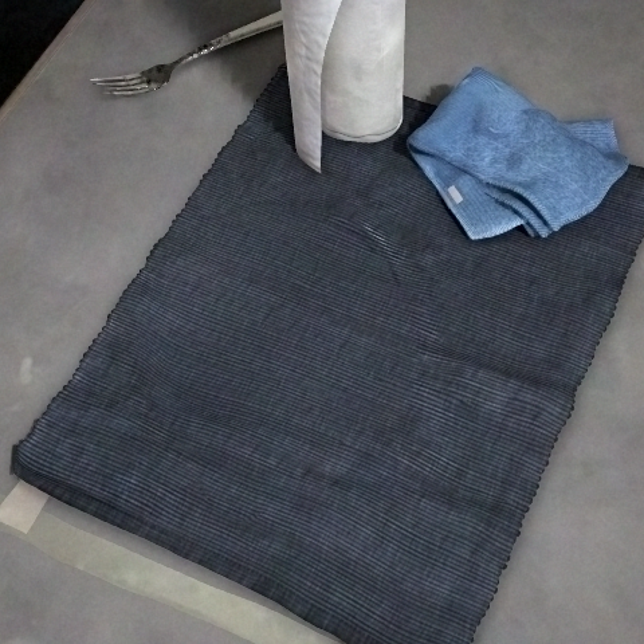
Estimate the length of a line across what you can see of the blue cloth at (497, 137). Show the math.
Actual span ≈ 13.9 cm
Opposite edges: (449, 92), (583, 218)
Span in the image = √((583 - 449)² + (218 - 92)²) = 184 px
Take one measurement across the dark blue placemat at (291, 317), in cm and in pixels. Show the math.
Actual span ≈ 33.3 cm
Opposite edges: (146, 256), (560, 431)
Span in the image = √((560 - 146)² + (431 - 256)²) = 449 px
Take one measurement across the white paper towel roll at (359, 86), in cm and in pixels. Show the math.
Actual span ≈ 9.0 cm
Opposite edges: (289, 86), (402, 86)
Span in the image = 402 - 289 = 113 px
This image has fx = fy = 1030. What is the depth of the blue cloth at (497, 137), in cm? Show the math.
Distance = focal length × actual span / span in the image = 1030 × 13.9 / 184 = 77.8 cm
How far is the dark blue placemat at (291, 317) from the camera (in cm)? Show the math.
Distance = focal length × actual span / span in the image = 1030 × 33.3 / 449 = 76.4 cm
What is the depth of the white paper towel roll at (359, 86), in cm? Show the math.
Distance = focal length × actual span / span in the image = 1030 × 9.0 / 113 = 82.0 cm
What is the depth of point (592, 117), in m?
0.829
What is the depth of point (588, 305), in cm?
73.5
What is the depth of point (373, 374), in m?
0.733
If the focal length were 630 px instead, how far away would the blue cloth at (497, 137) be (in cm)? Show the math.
Distance = focal length × actual span / span in the image = 630 × 13.9 / 184 = 47.6 cm
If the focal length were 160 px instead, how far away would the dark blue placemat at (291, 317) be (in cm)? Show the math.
Distance = focal length × actual span / span in the image = 160 × 33.3 / 449 = 11.9 cm
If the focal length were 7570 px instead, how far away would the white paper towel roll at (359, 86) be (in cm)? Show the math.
Distance = focal length × actual span / span in the image = 7570 × 9.0 / 113 = 602.9 cm
